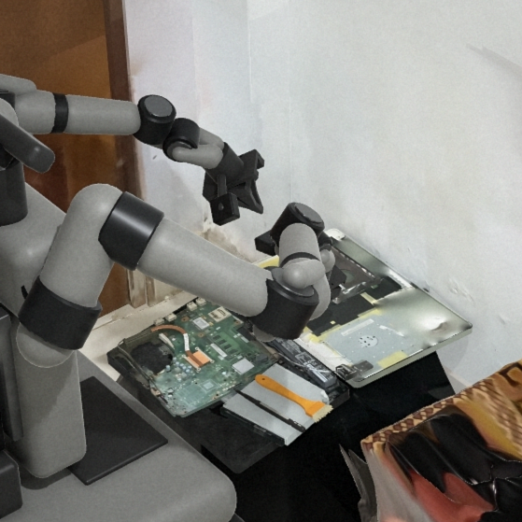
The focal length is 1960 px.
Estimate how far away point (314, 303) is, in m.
2.566
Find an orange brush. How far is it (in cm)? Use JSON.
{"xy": [266, 382], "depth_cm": 297.7}
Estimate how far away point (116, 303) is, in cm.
351.8
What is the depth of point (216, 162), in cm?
317.0
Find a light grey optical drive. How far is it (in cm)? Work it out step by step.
Position in the image: (241, 409)
Opposite edges: (255, 432), (266, 411)
Size in the image = sqrt((266 - 255)^2 + (432 - 411)^2) = 24 px
Physical size ≈ 3.7 cm
Distance = focal length * physical size / size in the image = 1960 * 3.7 / 24 = 302.2 cm
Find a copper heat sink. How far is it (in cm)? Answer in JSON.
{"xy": [197, 358], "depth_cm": 305.3}
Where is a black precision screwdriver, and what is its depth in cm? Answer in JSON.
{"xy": [271, 411], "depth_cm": 292.4}
